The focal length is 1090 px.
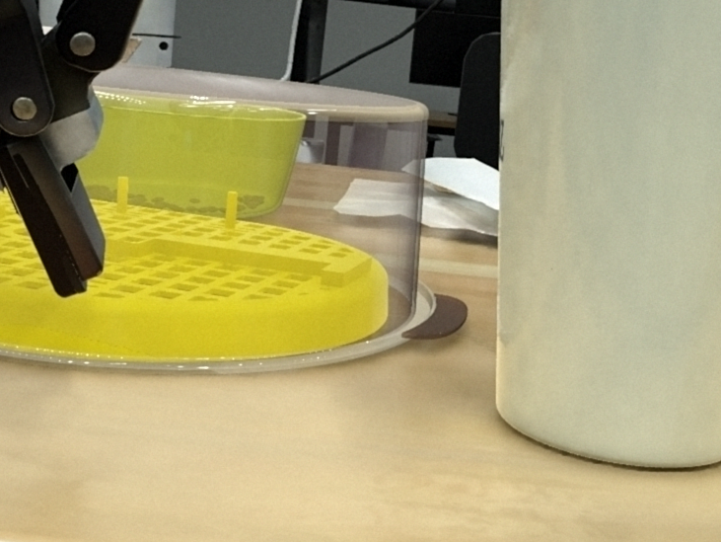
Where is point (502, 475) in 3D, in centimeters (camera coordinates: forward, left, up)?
(22.7, -3.0, -4.2)

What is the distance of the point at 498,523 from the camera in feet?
0.668

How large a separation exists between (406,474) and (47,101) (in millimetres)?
107

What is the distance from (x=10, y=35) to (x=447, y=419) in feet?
0.421

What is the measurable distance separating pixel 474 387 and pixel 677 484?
0.068 metres

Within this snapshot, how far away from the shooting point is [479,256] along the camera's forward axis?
1.543ft

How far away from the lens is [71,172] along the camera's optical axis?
0.262 metres

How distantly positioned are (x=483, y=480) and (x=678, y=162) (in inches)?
2.98

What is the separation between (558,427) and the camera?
0.240 m

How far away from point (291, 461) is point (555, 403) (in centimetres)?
6.0

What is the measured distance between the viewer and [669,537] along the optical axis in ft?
0.668

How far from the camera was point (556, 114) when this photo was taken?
0.226 meters

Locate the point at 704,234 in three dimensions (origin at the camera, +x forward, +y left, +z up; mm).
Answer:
(220, -71, 7)

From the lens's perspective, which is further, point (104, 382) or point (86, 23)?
point (104, 382)

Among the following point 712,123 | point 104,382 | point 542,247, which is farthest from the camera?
point 104,382

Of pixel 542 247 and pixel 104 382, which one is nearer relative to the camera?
pixel 542 247

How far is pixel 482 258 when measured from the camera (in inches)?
18.36

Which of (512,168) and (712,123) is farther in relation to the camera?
(512,168)

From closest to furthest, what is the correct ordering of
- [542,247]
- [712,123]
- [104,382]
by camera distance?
[712,123]
[542,247]
[104,382]

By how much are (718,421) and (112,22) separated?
0.155 m

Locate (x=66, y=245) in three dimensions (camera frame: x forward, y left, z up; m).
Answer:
(0.246, 0.065, 0.006)

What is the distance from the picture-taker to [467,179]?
62.0cm

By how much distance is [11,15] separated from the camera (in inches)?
8.73
